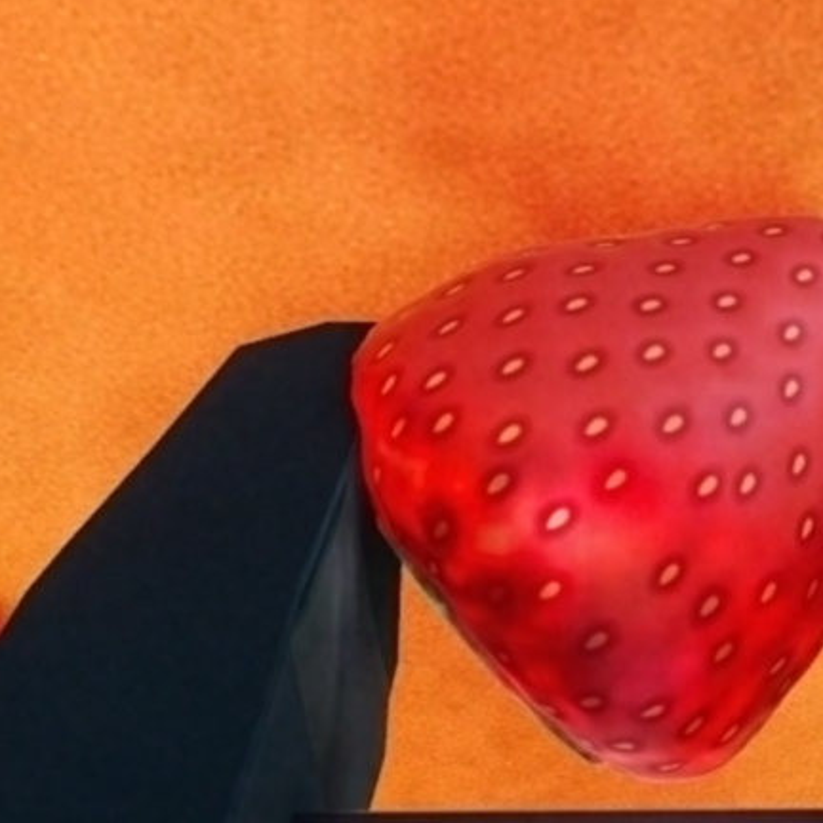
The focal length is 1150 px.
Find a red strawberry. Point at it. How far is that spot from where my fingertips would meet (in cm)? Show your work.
Where the fingertips would meet: at (622, 414), depth ≈ 9.7 cm
Red strawberry: at (702, 444), depth ≈ 7.2 cm
Forward = object depth - fingertip depth = 7.2 - 9.7 = -2.5 cm
Right of the fingertips ≈ 0.4 cm
Down from the fingertips ≈ -0.1 cm
Straight-line distance = √(forward² + right² + down²) = √((-2.5)² + 0.4² + (-0.1)²) = 2.5 cm
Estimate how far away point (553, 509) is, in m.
0.07
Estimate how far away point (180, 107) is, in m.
0.11
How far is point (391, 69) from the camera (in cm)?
10.9
